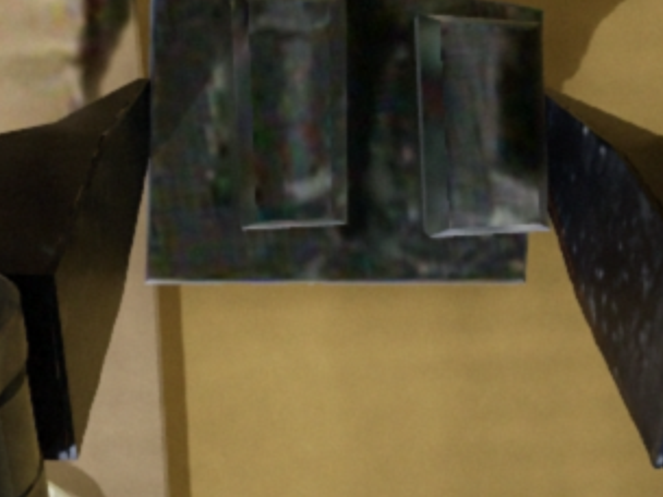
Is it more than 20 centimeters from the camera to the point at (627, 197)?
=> no
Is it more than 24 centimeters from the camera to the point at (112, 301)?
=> no
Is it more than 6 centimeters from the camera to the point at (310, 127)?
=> yes
